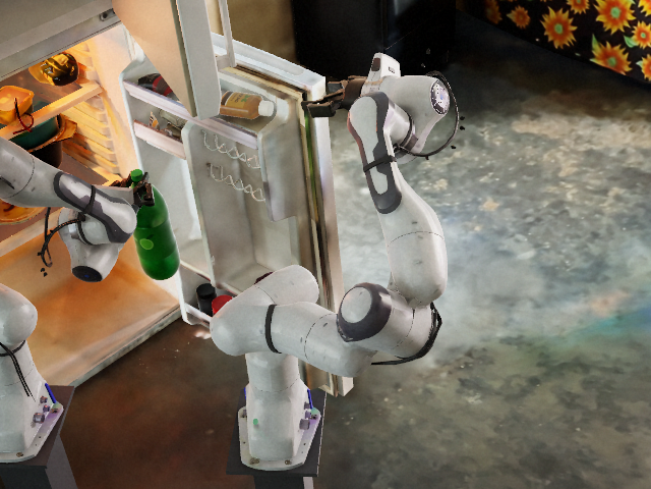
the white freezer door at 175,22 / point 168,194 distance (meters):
0.85
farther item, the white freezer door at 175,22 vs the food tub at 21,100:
food tub
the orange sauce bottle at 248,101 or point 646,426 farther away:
point 646,426
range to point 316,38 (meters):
4.10
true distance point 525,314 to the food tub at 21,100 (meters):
1.56
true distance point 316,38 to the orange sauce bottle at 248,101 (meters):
1.74
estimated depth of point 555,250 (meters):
3.42
